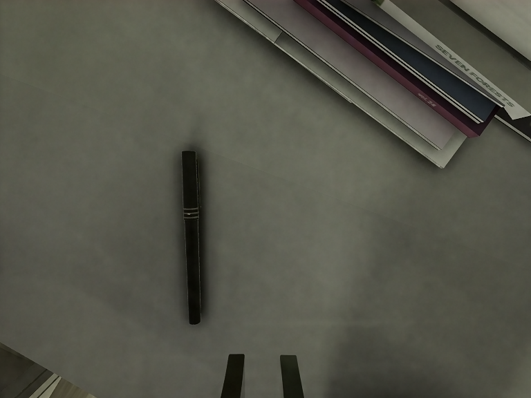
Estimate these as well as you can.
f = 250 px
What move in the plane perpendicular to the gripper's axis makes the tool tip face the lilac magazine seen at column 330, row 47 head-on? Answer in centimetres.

right by 4.4 centimetres, then up by 17.6 centimetres

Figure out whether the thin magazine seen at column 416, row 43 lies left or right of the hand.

right

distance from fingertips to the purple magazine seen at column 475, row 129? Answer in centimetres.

19.8 centimetres

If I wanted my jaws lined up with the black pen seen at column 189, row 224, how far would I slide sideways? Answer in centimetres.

left by 5.6 centimetres

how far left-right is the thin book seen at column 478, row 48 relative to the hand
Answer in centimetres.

right by 12.8 centimetres

